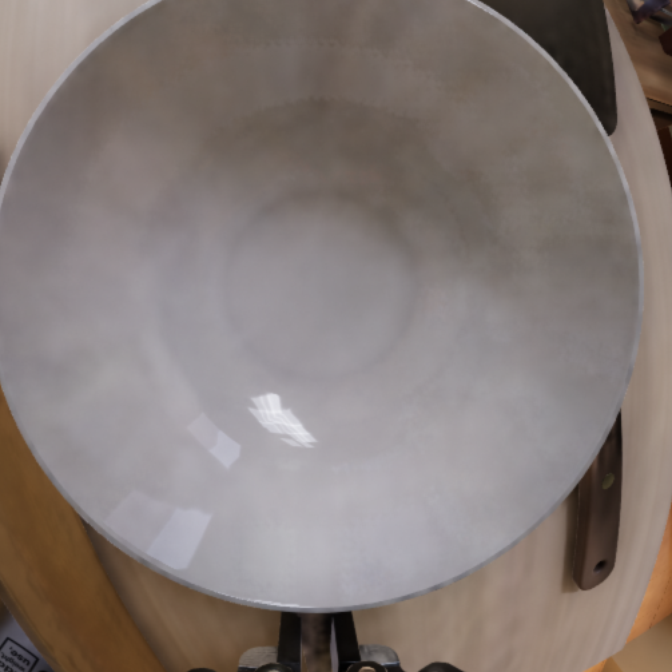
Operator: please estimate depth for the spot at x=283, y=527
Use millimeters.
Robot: 90 mm
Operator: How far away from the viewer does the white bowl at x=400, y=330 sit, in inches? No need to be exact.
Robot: 5 in
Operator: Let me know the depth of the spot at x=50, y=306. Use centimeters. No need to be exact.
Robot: 7 cm
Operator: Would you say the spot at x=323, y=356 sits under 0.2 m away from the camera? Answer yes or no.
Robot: yes
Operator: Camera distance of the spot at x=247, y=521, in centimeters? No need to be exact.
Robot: 9 cm
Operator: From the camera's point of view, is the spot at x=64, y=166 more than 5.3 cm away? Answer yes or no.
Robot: yes
